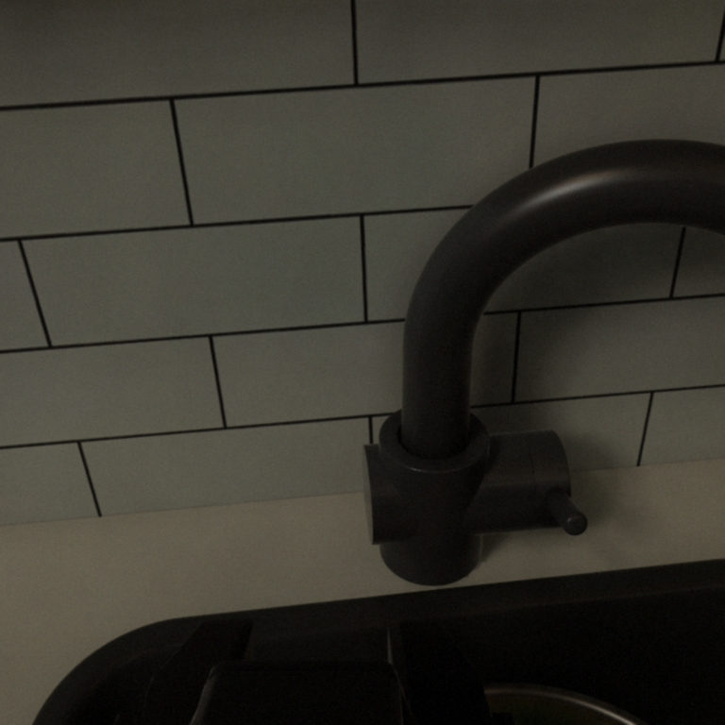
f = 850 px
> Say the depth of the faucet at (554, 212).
The range from the camera to the faucet at (554, 212) is 198 millimeters.
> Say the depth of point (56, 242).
The range from the camera to point (56, 242) is 243 millimeters.
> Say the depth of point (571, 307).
The range from the camera to point (571, 307) is 271 millimeters.
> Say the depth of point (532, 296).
The range from the camera to point (532, 296) is 267 millimeters.
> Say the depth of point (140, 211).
The range from the camera to point (140, 211) is 240 millimeters.
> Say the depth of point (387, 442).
The range from the camera to point (387, 442) is 254 millimeters.
